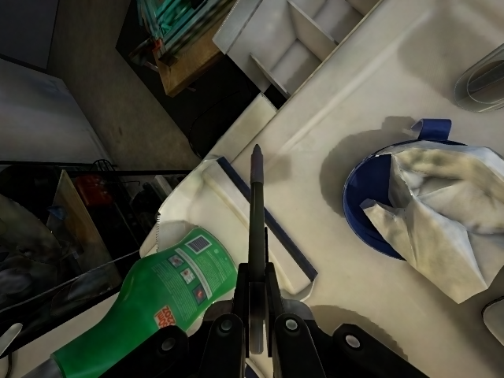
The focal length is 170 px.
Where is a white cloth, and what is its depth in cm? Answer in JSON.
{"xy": [425, 226], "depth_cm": 12.1}
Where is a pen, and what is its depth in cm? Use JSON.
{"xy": [257, 285], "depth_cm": 8.7}
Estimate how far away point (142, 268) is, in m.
0.20
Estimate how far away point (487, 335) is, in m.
0.17
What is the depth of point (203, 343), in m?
0.06
